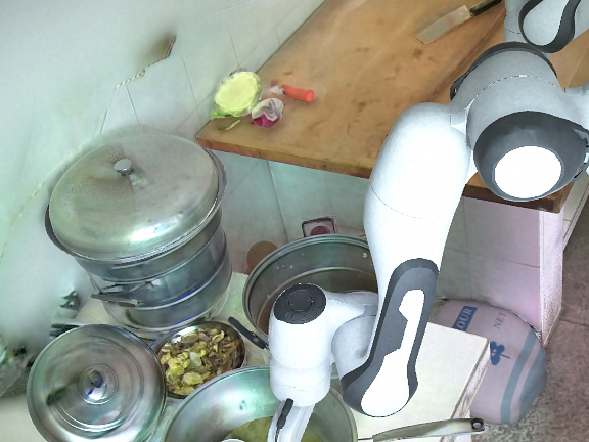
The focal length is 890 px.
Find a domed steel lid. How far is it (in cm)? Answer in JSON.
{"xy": [109, 365], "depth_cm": 164.6}
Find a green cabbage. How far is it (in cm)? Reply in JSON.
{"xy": [244, 97], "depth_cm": 216.3}
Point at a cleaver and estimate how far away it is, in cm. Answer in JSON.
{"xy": [433, 35], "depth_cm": 234.2}
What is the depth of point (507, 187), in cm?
93.2
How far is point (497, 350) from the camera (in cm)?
232.6
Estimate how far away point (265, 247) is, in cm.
238.2
